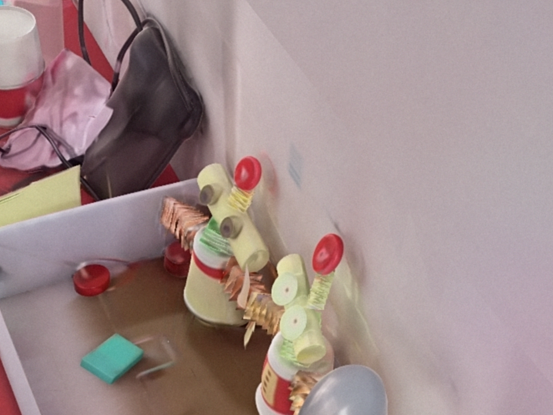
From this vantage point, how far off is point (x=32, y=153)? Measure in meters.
approximately 1.38 meters
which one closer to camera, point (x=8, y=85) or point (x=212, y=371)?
point (x=212, y=371)
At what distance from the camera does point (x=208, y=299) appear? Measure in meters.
approximately 1.15 meters
